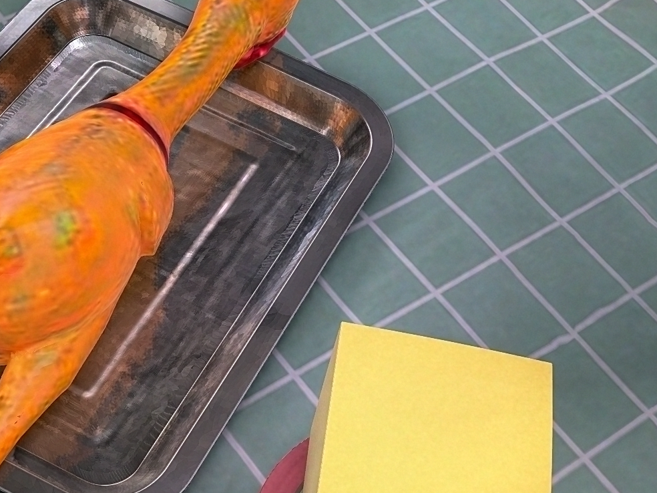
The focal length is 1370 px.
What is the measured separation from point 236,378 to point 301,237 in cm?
8.5

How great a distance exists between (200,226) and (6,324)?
5.21 inches

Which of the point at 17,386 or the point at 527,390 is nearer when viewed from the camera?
the point at 527,390

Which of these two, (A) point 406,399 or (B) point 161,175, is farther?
(B) point 161,175

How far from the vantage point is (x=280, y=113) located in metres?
0.642

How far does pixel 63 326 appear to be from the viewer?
1.615 ft

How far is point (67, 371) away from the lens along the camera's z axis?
501 millimetres

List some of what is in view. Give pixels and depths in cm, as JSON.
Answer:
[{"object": "orange rubber chicken", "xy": [61, 296], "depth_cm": 48.3}]

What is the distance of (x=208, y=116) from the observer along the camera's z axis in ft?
2.082

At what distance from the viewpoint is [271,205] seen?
0.608 m

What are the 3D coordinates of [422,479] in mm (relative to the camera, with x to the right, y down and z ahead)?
(28, 70, 408)

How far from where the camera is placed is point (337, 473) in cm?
40.4

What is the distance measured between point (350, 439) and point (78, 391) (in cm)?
16.1

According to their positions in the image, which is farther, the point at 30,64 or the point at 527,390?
the point at 30,64

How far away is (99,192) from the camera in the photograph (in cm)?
49.9

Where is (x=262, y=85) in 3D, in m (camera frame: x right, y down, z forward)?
(-0.031, -0.076, 0.642)

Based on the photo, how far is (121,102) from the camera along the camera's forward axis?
0.553m

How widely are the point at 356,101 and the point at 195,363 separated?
15.6cm
